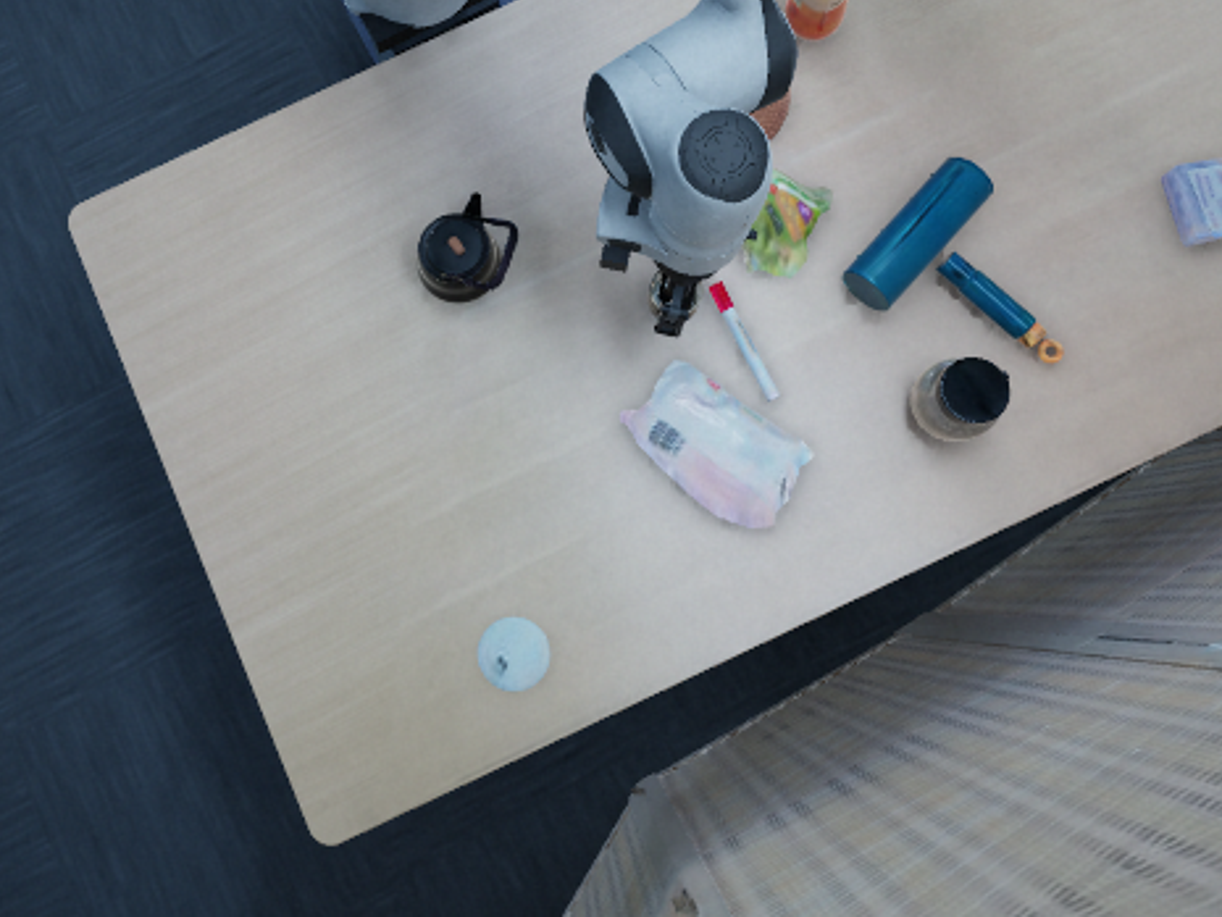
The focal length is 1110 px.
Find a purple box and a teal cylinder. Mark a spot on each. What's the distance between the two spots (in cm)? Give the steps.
Purple box: at (1194, 198), depth ≈ 119.6 cm
Teal cylinder: at (952, 203), depth ≈ 117.8 cm
Offset in the image plane ≈ 26.8 cm
Depth offset = 119.6 - 117.8 = 1.8 cm
Total distance = √(offset in the image plane² + depth offset²) = √(26.8² + 1.8²) = 26.9 cm
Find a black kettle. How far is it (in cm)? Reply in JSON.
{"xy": [487, 271], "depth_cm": 121.3}
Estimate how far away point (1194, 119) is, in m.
1.238
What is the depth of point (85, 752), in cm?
189.2
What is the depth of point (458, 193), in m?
1.289
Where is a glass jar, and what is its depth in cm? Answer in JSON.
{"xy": [928, 379], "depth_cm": 114.3}
